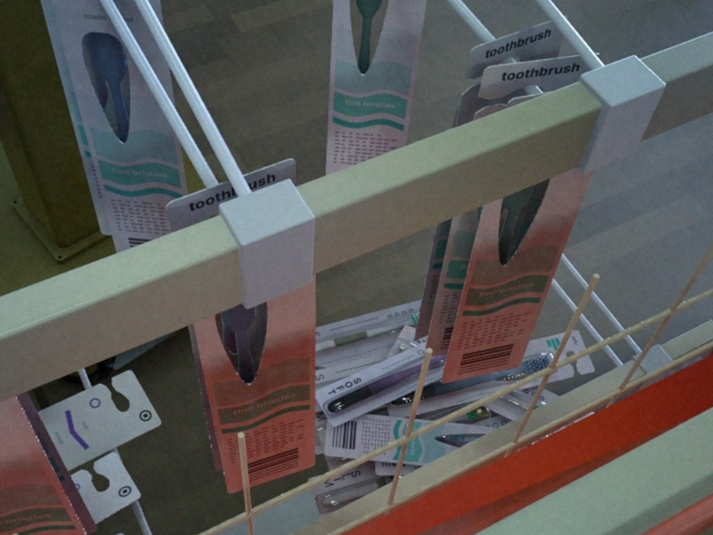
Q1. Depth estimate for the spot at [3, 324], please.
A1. 0.251 metres

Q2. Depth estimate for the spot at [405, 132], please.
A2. 0.564 metres

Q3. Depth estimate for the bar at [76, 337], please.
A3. 0.266 metres

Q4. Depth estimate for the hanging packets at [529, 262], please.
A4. 0.454 metres

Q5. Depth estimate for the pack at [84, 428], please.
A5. 0.629 metres

